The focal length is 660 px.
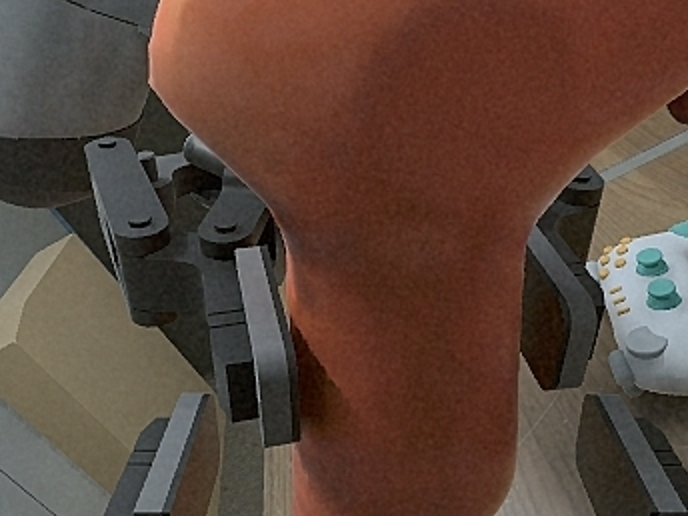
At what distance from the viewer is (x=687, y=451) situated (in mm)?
371

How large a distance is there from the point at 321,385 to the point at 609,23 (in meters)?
0.074

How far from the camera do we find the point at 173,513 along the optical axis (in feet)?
0.397

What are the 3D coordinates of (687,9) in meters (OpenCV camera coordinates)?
(0.047, -0.034, 0.090)

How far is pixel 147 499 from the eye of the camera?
122 millimetres

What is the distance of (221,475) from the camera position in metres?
1.942

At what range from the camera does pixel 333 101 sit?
0.270 feet

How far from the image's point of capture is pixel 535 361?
137 millimetres

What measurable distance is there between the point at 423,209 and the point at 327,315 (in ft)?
0.096

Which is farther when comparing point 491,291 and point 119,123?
point 119,123

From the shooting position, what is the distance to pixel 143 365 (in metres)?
1.835

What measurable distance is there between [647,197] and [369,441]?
20.36 inches

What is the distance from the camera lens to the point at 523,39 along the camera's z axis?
82 millimetres

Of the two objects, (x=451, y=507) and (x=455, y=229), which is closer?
(x=455, y=229)

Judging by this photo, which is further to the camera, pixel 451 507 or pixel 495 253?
pixel 451 507

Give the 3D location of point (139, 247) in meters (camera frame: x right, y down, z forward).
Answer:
(-0.043, -0.002, 0.143)
